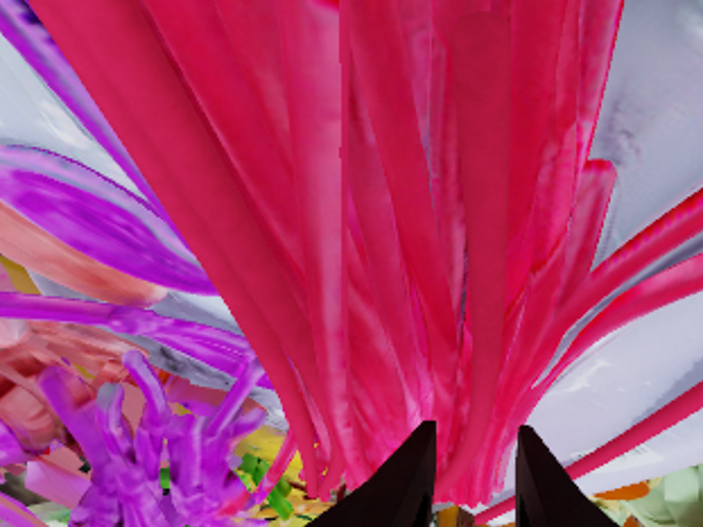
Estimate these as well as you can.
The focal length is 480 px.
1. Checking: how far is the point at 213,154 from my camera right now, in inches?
3.0
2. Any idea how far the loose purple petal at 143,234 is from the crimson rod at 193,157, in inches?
3.7
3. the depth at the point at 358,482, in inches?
7.6
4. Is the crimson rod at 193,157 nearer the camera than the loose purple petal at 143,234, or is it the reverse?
crimson rod
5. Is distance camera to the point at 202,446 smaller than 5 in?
Nope
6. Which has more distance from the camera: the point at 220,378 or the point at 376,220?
point at 220,378
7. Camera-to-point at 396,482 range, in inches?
3.0
